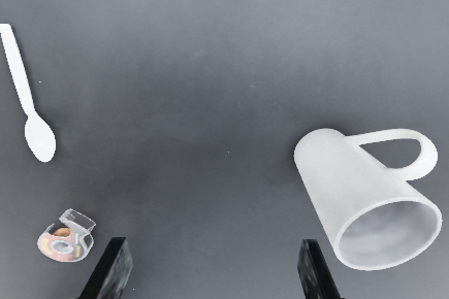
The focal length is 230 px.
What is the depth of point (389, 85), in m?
0.263
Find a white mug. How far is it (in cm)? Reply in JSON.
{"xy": [380, 207], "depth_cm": 23.5}
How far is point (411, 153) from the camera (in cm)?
30.7
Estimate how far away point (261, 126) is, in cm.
27.7
